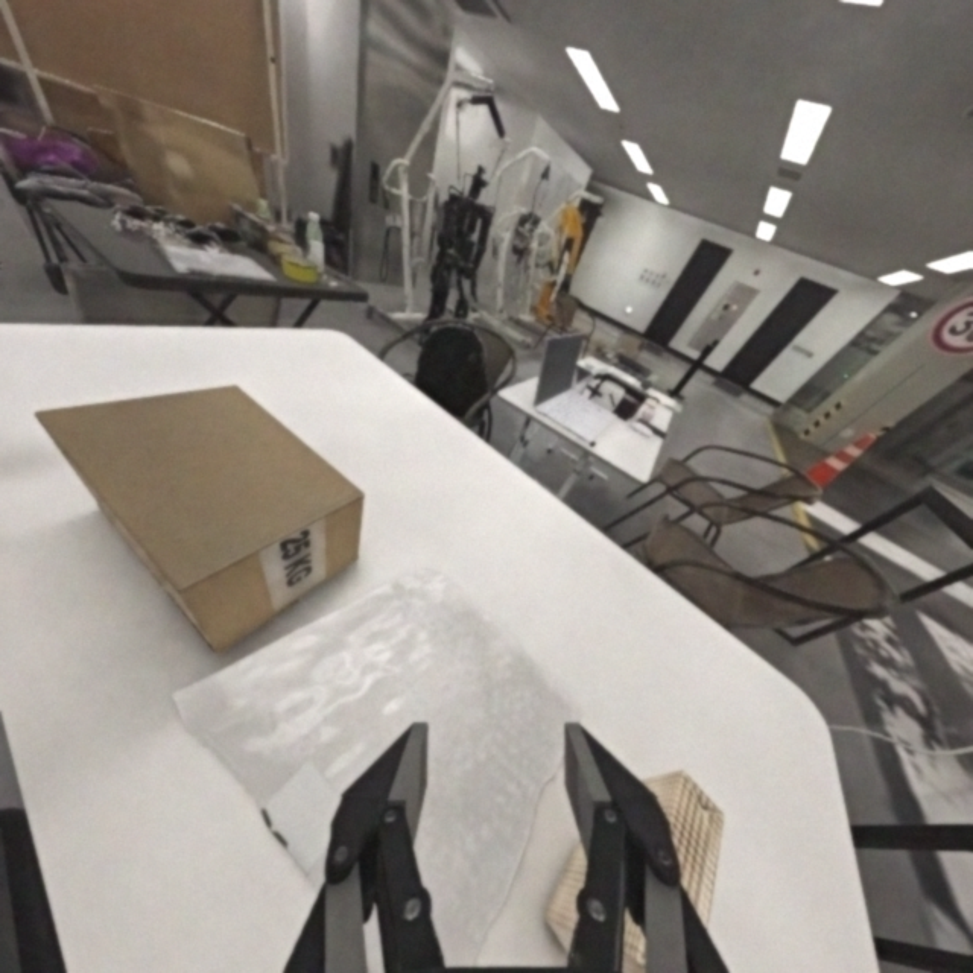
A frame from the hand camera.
(1) Which of the brown cardboard box seen at column 266, row 543 and the spot at column 637, row 941 is closer to the fingertips of the robot arm?
Solution: the spot at column 637, row 941
(2) Distance the end effector must still advance to draw even with the spot at column 110, row 920? In cm, please. Round it.
Solution: 3 centimeters
(3) How far away does the spot at column 265, row 862 sit from the point where this was shot? In cm, please. Round it.
Solution: 20 centimeters
(4) Looking at the image, how far left or right of the fingertips is the spot at column 265, row 862? In cm, please. Round it.
Solution: 15 centimeters left
(5) Sideways, where's the spot at column 110, row 920 compared to the fingertips? In cm, please. Round it.
Solution: 21 centimeters left
